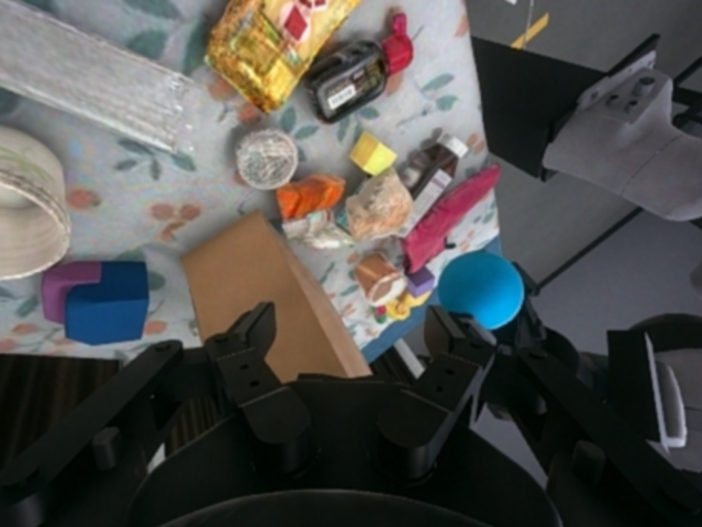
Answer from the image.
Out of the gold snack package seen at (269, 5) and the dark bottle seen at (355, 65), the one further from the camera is the dark bottle.
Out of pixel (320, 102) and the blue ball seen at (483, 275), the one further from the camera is pixel (320, 102).
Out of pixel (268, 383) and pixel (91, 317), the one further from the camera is pixel (91, 317).
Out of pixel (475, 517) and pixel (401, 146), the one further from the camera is pixel (401, 146).
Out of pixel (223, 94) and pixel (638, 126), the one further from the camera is pixel (638, 126).
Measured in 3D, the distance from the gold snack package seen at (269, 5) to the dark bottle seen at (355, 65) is 8.5 centimetres.
